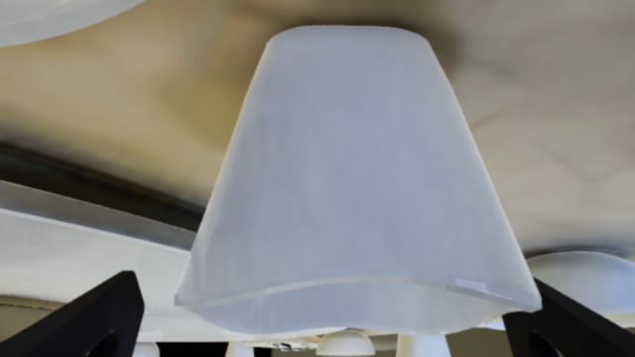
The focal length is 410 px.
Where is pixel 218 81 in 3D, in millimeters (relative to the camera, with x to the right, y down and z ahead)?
(-29, -28, 118)

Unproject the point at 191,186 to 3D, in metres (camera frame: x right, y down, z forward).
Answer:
(-0.057, 0.004, 0.186)

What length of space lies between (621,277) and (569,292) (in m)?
0.032

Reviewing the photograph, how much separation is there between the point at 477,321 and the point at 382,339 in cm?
124.0

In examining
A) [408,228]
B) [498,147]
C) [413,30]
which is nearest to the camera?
[408,228]

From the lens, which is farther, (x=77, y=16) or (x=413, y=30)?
(x=413, y=30)

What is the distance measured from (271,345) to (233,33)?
995 mm

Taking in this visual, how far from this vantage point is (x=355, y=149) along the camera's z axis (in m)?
0.072

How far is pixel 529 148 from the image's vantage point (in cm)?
15.2

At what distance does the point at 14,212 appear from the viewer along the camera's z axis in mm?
137

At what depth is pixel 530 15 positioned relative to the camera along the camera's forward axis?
96 mm

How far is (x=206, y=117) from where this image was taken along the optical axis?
0.135 meters

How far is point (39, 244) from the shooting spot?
0.561ft

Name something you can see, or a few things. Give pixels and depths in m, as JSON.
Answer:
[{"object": "white cup", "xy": [380, 202], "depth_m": 0.065}]

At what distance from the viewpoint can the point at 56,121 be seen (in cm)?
13.8

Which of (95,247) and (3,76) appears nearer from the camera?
(3,76)

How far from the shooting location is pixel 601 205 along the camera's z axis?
204mm

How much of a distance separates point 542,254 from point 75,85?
0.970 feet
